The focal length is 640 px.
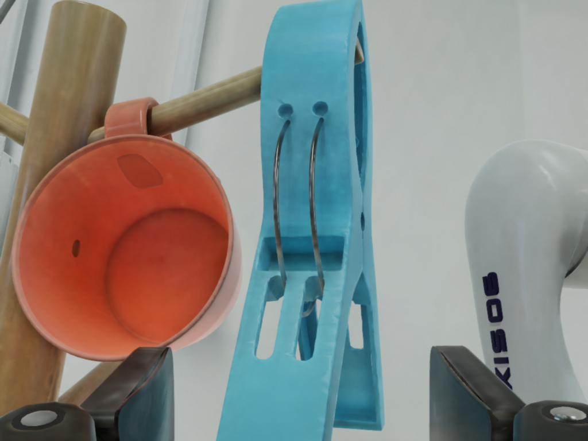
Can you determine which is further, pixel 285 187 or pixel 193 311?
pixel 193 311

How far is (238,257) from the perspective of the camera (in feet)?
0.541

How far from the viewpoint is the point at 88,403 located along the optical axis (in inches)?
3.47

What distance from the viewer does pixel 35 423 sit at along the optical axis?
0.243 feet

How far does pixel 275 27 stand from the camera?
16.3 cm

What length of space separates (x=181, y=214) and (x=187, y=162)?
0.115 ft

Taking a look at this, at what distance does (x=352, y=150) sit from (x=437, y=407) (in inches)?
2.52

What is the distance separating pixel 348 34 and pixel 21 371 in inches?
4.92

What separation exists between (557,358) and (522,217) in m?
0.082

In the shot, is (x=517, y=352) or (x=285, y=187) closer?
(x=285, y=187)

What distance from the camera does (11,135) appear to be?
7.76 inches

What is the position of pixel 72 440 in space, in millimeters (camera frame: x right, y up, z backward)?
(-24, -24, -69)

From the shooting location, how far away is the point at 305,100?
152 mm

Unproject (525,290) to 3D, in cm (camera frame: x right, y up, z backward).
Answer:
(13.2, -4.0, -36.6)

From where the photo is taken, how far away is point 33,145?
0.601 feet

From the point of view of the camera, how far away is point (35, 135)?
184mm

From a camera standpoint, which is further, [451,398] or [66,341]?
[66,341]
